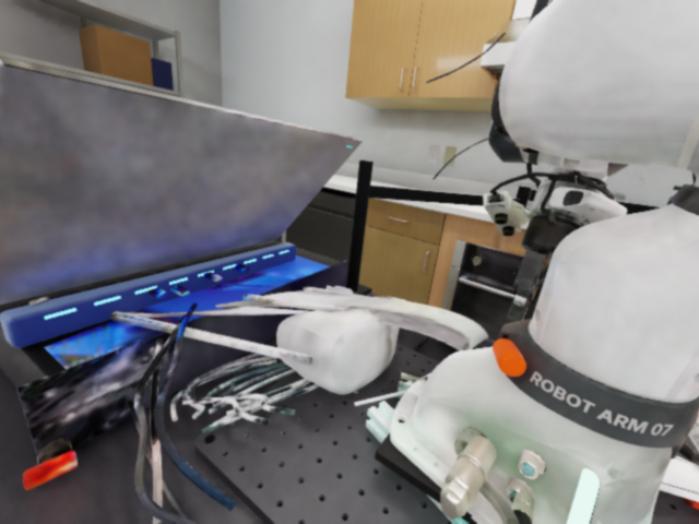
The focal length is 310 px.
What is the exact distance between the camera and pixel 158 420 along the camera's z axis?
0.248m

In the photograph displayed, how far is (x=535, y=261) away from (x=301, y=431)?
0.373 m

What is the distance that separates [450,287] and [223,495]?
1.312 m

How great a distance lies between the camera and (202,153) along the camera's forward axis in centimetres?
30.3

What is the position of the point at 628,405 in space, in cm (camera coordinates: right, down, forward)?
(17.7, 9.1, 18.5)

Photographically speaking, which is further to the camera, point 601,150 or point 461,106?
point 461,106

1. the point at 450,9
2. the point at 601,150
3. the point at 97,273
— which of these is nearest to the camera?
the point at 601,150

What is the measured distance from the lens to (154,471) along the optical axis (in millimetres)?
257

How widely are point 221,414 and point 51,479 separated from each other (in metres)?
0.138

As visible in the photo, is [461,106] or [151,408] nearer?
[151,408]

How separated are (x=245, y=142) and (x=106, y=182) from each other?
4.85 inches

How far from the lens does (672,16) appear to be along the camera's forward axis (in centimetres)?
14.7

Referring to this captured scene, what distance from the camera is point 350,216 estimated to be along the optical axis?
174.7cm

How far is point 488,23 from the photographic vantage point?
1.360 meters

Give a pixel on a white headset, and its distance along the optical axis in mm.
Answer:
(343,329), 354 mm

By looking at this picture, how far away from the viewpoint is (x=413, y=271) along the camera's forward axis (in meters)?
1.556

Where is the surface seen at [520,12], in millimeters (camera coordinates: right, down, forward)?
(734, -1063, 1278)

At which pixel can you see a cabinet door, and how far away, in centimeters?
[391, 49], 167.9 centimeters

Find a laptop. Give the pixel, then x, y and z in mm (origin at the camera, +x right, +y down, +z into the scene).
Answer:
(166, 226), at (-207, -40, 368)

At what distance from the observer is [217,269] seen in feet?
1.539
